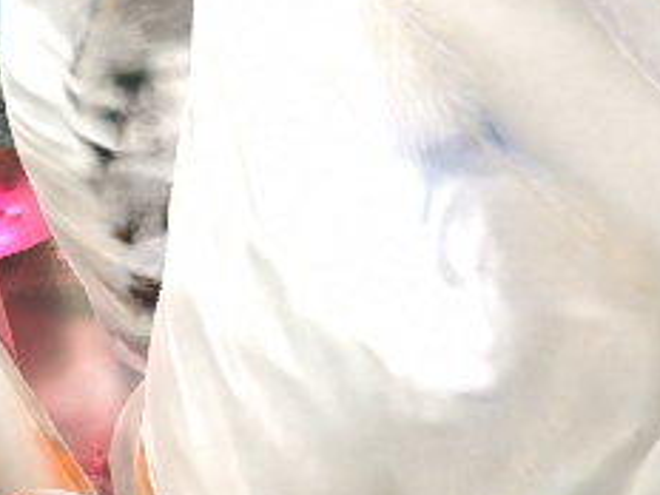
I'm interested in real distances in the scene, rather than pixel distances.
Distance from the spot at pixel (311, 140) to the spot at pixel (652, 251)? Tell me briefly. 9.1 centimeters
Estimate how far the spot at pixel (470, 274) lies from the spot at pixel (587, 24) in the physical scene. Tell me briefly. I'd say 11.4 centimeters.
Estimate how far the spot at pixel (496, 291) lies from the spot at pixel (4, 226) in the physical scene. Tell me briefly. ~43.0 centimeters
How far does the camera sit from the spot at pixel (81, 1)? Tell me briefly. The camera is 72.5 centimeters from the spot at pixel (81, 1).
